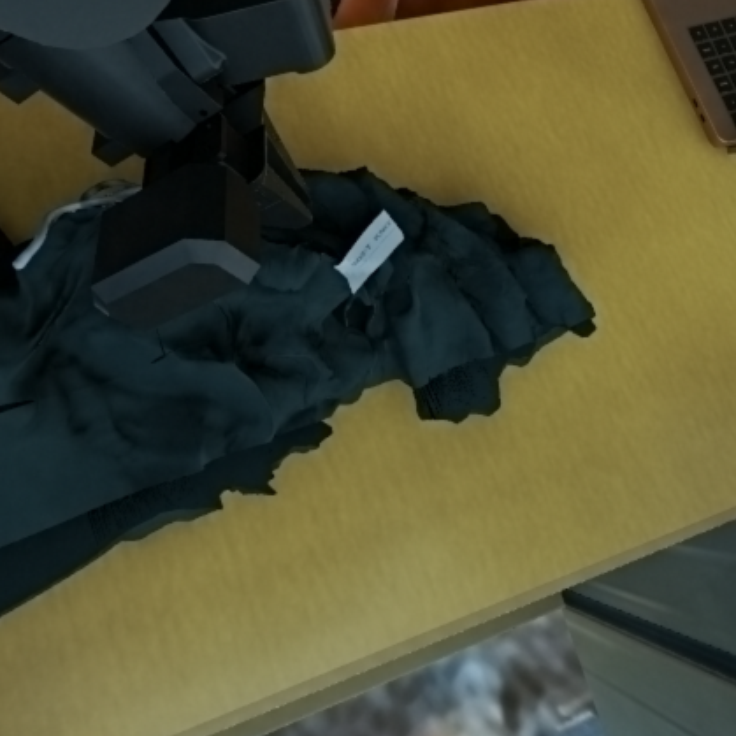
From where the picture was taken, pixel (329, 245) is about 14.1 in away.
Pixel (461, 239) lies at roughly 16.4 in from the camera.
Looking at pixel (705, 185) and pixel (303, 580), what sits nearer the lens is pixel (303, 580).
